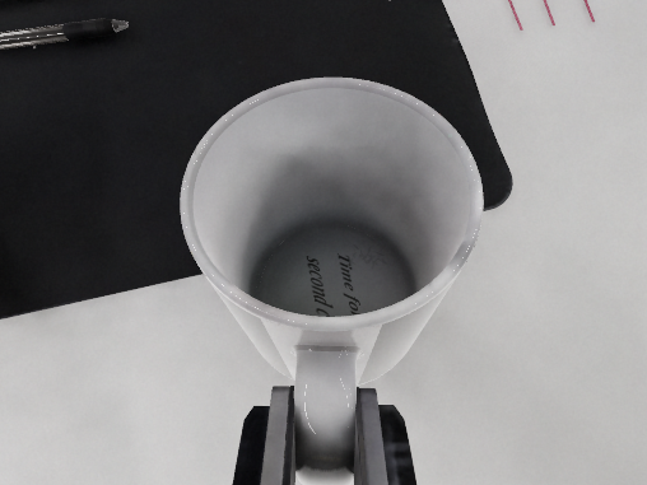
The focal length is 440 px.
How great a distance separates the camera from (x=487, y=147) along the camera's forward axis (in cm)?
27.7

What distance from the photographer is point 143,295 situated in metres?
0.24

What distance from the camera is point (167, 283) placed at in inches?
9.75

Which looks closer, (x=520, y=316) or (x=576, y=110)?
(x=520, y=316)

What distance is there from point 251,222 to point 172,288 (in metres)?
0.08

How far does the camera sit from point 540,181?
27.2 centimetres

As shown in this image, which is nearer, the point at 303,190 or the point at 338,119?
the point at 338,119

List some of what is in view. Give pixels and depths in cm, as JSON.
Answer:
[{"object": "clear ballpoint", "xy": [68, 35], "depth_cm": 28.8}]

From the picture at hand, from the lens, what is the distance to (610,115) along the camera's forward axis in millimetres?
289

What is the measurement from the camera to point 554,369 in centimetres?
23.7

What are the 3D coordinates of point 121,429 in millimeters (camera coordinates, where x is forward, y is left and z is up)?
(223, 101, -94)

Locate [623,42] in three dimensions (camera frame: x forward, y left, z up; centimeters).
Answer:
(30.8, -20.7, 13.8)

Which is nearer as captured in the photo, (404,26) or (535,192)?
(535,192)

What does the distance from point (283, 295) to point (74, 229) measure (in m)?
0.13

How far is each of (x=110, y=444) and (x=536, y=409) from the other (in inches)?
8.54

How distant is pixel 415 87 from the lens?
0.29 m

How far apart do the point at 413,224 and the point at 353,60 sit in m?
0.16

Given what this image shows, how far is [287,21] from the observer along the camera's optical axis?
0.31m
